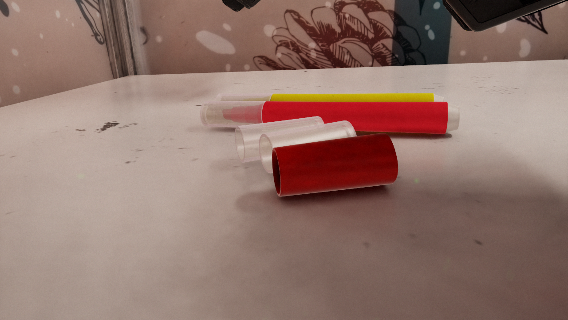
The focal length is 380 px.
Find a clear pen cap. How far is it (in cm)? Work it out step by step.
Location: (245, 110)
Edges: (232, 101), (232, 127)
Apparent size = 127 − 101 = 26 px
Actual size ≈ 1.5 cm
Distance = focal length × actual size / apparent size = 380 × 1.5 / 26 = 21.9 cm
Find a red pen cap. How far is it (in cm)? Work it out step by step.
Location: (312, 160)
Edges: (272, 172), (396, 157)
Apparent size = √((396 − 272)² + (172 − 157)²) = 125 px
Actual size ≈ 4.0 cm
Distance = focal length × actual size / apparent size = 380 × 4.0 / 125 = 12.2 cm
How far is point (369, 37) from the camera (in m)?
0.591
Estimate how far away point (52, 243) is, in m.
0.103
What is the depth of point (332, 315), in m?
0.073
